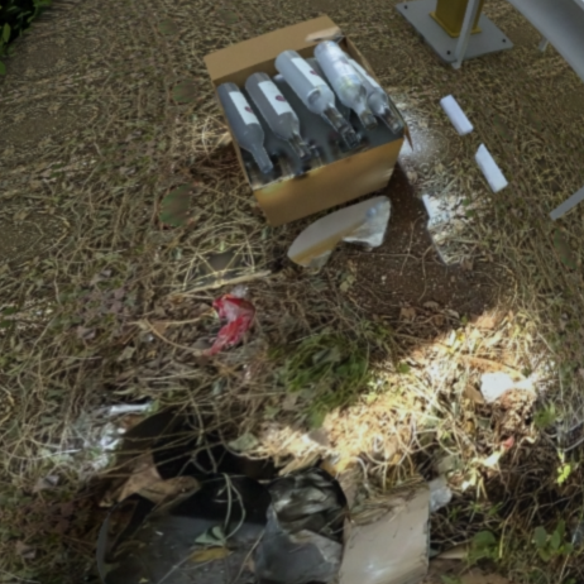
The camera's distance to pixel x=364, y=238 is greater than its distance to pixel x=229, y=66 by 11 inches.
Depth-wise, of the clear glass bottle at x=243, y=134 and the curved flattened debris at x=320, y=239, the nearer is the clear glass bottle.
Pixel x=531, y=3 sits 23 inches from the camera.
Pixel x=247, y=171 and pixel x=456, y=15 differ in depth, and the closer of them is pixel x=247, y=171.
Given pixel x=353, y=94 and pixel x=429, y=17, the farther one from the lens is pixel x=429, y=17.
